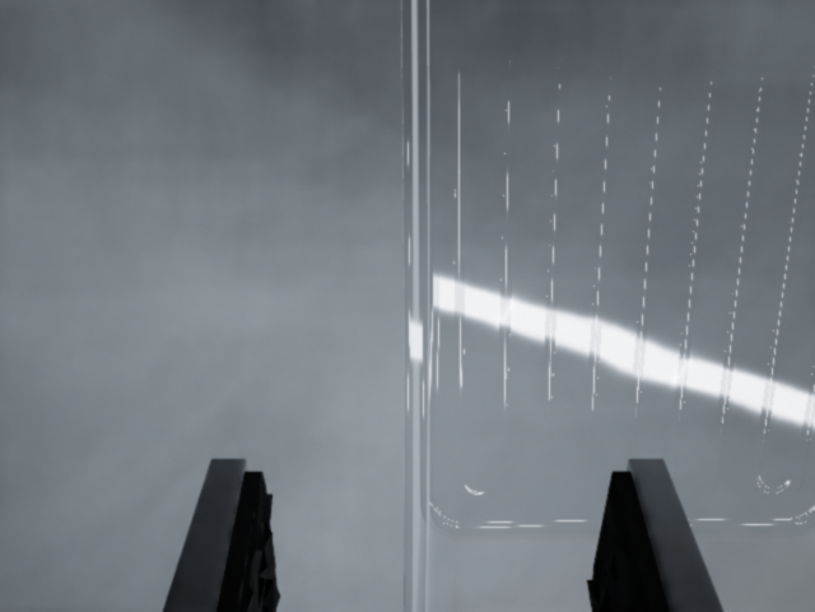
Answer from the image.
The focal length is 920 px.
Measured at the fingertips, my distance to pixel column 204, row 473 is 109 mm.
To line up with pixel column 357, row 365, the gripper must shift left.
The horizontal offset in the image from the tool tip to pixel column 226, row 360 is 43 mm left.
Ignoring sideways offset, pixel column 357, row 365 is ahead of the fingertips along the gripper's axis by 79 mm.
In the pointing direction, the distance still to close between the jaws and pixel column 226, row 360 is 80 mm.
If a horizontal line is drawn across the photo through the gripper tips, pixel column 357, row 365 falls above it.
